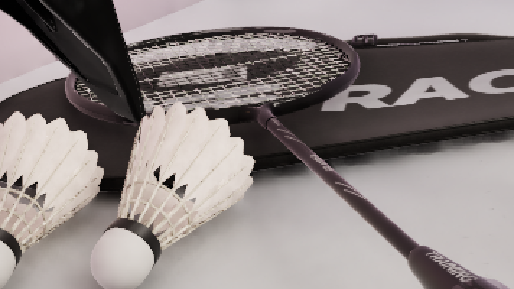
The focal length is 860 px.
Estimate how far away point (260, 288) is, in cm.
36.1
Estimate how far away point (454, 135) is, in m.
0.47
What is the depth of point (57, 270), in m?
0.40
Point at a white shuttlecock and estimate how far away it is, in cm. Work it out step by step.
Pixel: (224, 164)
Endpoints: (104, 232), (227, 128)
Span in the image = √((227 - 104)² + (232 - 128)²) = 161 px
Real span ≈ 7.5 cm
Distance from the camera = focal length · real span / span in the image = 860 · 7.5 / 161 = 40.1 cm
